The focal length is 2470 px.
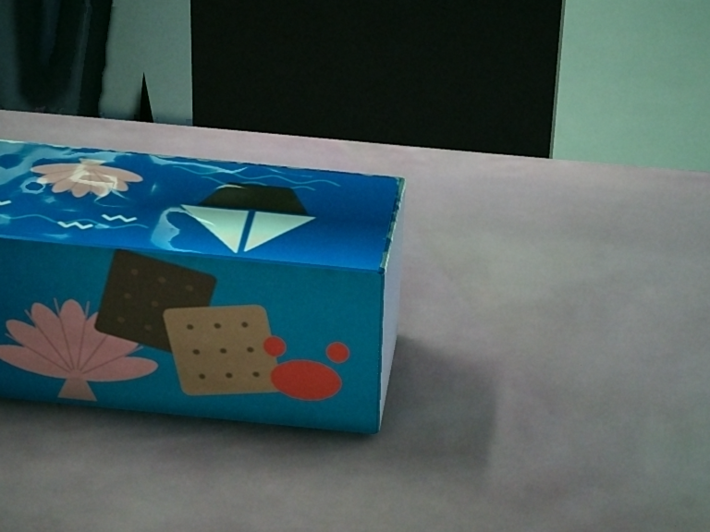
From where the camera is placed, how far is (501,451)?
64.3 centimetres

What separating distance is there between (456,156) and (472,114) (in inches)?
7.82

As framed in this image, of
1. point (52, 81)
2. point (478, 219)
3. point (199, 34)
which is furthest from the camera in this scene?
point (52, 81)

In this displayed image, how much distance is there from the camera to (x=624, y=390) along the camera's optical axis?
2.181 ft

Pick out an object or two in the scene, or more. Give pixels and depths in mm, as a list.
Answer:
- blue box (78, 231): 626 mm

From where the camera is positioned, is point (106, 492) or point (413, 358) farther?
point (413, 358)

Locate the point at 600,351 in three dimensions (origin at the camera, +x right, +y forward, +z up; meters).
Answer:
(0.067, 0.678, -0.023)

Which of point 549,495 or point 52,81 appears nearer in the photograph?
point 549,495

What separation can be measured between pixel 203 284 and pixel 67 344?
4.3 centimetres

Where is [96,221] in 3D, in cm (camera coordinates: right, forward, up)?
(-6.6, 63.0, 1.1)

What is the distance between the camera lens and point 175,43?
3.876 ft

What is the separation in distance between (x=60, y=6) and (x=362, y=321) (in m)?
0.424

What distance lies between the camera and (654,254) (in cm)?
71.6

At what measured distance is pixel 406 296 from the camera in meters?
0.697

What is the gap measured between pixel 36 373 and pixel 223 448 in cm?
5.3

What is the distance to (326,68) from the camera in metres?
0.947

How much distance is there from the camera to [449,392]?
2.174 ft

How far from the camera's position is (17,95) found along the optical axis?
0.997m
